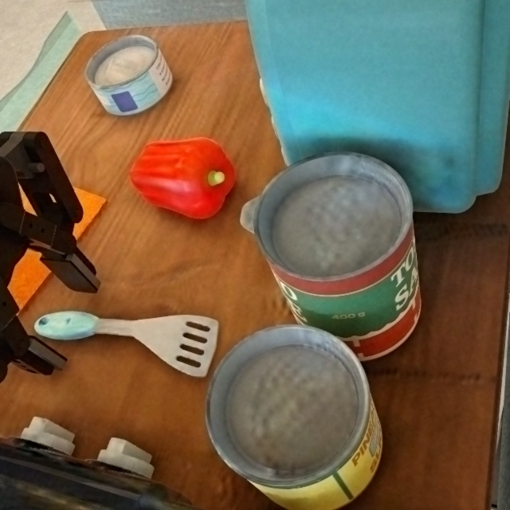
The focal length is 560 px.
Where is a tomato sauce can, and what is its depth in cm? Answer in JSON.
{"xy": [358, 221], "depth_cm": 24.8}
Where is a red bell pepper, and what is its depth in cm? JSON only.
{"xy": [174, 186], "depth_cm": 34.8}
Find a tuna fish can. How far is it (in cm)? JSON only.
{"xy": [128, 74], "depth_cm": 45.8}
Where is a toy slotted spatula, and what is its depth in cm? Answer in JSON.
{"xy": [165, 343], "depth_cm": 31.8}
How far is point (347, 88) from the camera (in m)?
0.246
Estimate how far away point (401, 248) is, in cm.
22.9
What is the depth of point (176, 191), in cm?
35.0
